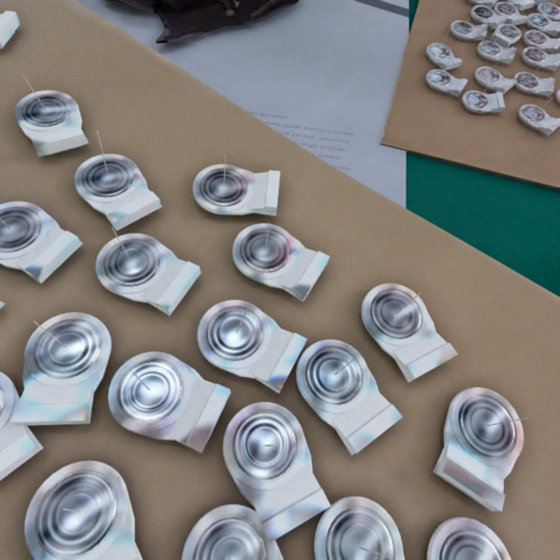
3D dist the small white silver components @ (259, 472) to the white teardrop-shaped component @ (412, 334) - 5.9cm
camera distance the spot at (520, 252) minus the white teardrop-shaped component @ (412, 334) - 13.0cm
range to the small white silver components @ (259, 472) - 9.5cm
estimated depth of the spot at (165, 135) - 14.8cm
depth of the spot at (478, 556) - 9.2cm
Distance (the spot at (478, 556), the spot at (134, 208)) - 13.2cm
